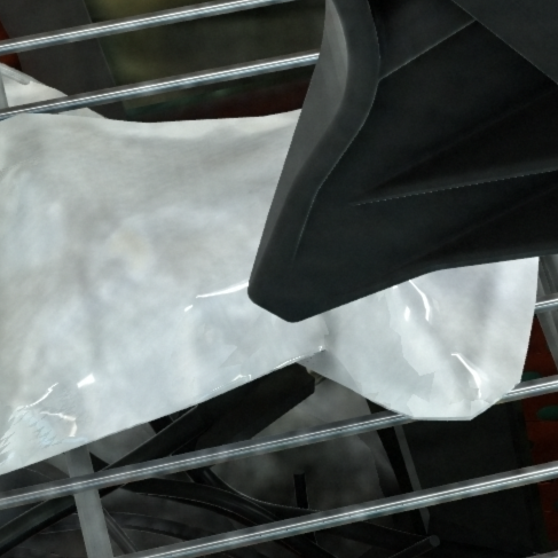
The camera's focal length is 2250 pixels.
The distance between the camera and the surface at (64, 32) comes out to 53 cm.
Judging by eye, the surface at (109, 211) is 47 cm from the camera.
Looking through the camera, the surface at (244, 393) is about 57 cm away.
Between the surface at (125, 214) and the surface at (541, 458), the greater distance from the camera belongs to the surface at (541, 458).
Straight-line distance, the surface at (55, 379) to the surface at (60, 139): 7 cm.
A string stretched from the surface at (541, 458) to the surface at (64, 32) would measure 31 cm.
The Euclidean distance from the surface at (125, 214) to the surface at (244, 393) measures 12 cm.
